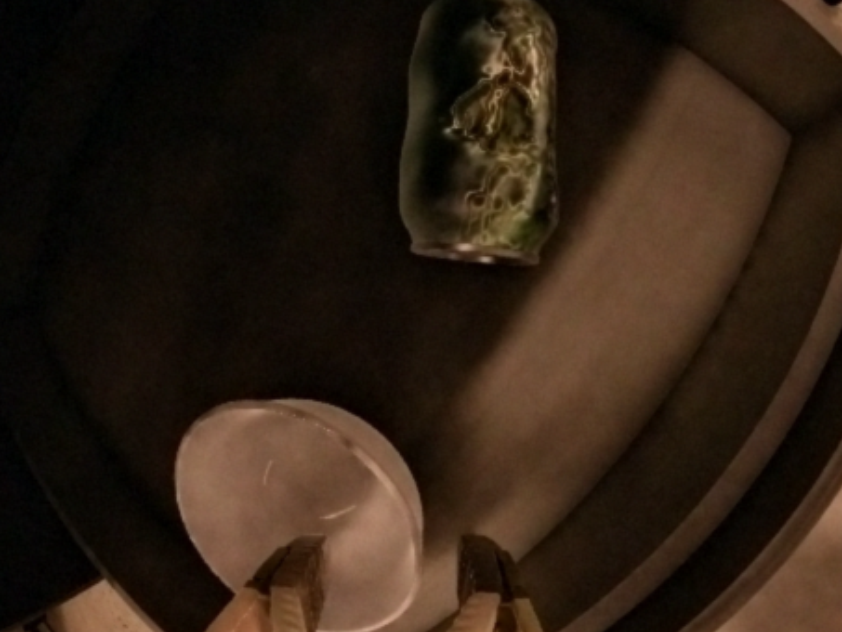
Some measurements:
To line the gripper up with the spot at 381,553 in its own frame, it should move 0.8 centimeters left and 3.2 centimeters down.
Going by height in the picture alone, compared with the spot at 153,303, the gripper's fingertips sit lower.
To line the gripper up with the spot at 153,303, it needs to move 17.9 centimeters left.
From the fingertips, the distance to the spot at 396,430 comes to 8.0 centimeters.
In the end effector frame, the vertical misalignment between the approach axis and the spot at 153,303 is 10.0 centimeters up.
